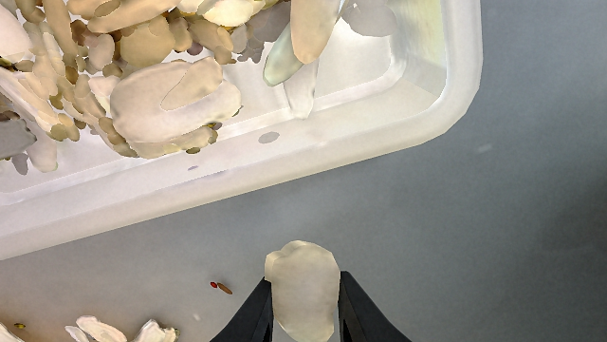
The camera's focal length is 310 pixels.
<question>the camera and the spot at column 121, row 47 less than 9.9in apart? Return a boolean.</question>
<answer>True</answer>
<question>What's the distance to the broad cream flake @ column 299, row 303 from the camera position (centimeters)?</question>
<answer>Close to 10.5cm.</answer>
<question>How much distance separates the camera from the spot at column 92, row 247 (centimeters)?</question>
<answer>I'd estimate 18.6cm.</answer>
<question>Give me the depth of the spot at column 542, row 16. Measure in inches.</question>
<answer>Its depth is about 5.2in.</answer>
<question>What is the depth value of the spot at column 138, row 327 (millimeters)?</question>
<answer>About 213mm.</answer>
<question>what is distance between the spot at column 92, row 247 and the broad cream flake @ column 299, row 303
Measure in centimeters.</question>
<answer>About 14.8cm, straight-line.</answer>
